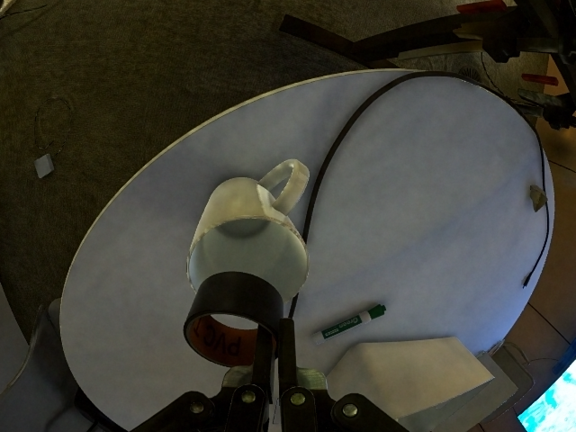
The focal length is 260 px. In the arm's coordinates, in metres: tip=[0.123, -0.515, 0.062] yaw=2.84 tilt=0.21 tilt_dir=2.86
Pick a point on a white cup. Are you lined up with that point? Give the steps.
White cup: at (248, 234)
Spot straight below the gripper: (250, 207)
Error right in the picture ≈ -0.003 m
Error up in the picture ≈ -0.029 m
Picture right, in the arm's axes = (cos(yaw), sin(yaw)) = (cos(2.84), sin(2.84)) = (-0.955, 0.297)
Picture up, in the arm's axes = (-sin(yaw), cos(yaw)) = (-0.297, -0.955)
Move = error right * picture right + error up * picture up = -0.003 * (-0.955, 0.297) + (-0.029) * (-0.297, -0.955) = (0.011, 0.027) m
Target = tip + move = (0.123, -0.515) + (0.011, 0.027) = (0.134, -0.488) m
Length of the move = sqrt(0.011^2 + 0.027^2) = 0.029 m
Lined up (within 0.02 m)? 0.029 >= 0.02, so no
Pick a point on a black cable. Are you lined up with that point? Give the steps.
Black cable: at (437, 73)
Spot straight below the gripper: (250, 207)
Error right in the picture ≈ 0.195 m
Error up in the picture ≈ 0.144 m
Picture right, in the arm's axes = (cos(yaw), sin(yaw)) = (cos(2.84), sin(2.84)) = (-0.955, 0.297)
Picture up, in the arm's axes = (-sin(yaw), cos(yaw)) = (-0.297, -0.955)
Move = error right * picture right + error up * picture up = 0.195 * (-0.955, 0.297) + 0.144 * (-0.297, -0.955) = (-0.229, -0.080) m
Target = tip + move = (0.123, -0.515) + (-0.229, -0.080) = (-0.106, -0.595) m
Length of the move = sqrt((-0.229)^2 + (-0.080)^2) = 0.243 m
Lined up (within 0.02 m)? 0.243 >= 0.02, so no
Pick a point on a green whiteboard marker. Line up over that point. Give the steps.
Green whiteboard marker: at (352, 322)
Spot straight below the gripper: (250, 207)
Error right in the picture ≈ 0.134 m
Error up in the picture ≈ -0.195 m
Picture right, in the arm's axes = (cos(yaw), sin(yaw)) = (cos(2.84), sin(2.84)) = (-0.955, 0.297)
Picture up, in the arm's axes = (-sin(yaw), cos(yaw)) = (-0.297, -0.955)
Move = error right * picture right + error up * picture up = 0.134 * (-0.955, 0.297) + (-0.195) * (-0.297, -0.955) = (-0.070, 0.226) m
Target = tip + move = (0.123, -0.515) + (-0.070, 0.226) = (0.053, -0.289) m
Length of the move = sqrt((-0.070)^2 + 0.226^2) = 0.237 m
Lined up before moving (within 0.02 m)? 0.237 >= 0.02, so no
